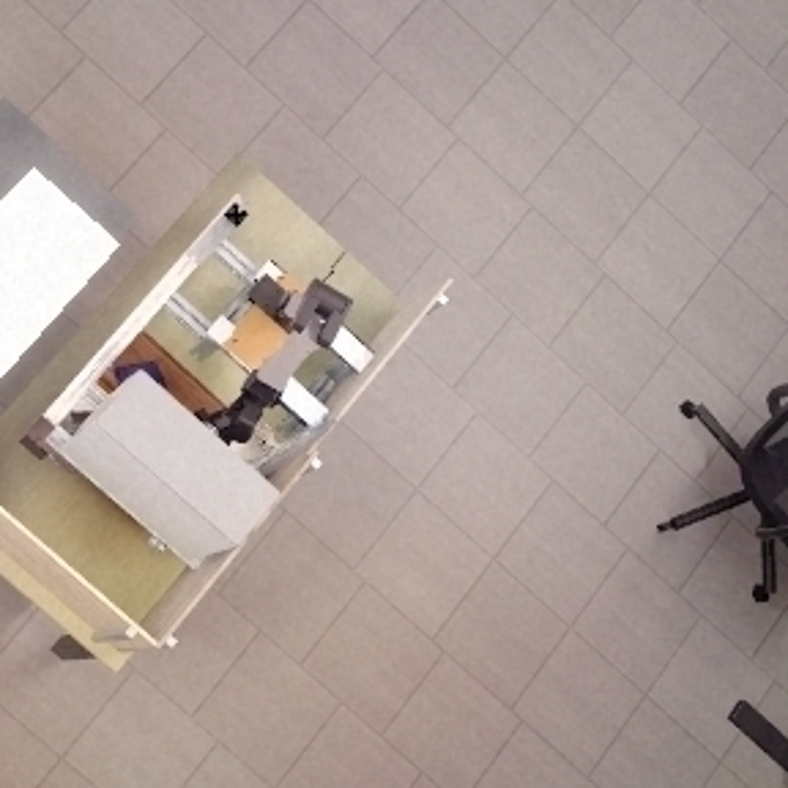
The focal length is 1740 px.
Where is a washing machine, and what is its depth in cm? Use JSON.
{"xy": [119, 439], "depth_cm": 340.6}
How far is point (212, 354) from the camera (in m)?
4.014
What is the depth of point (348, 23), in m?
5.176
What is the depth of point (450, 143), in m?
5.204
